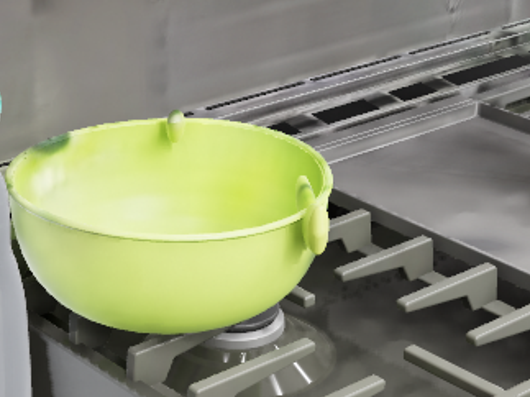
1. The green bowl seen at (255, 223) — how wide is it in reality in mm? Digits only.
182
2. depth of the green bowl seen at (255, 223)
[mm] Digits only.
982
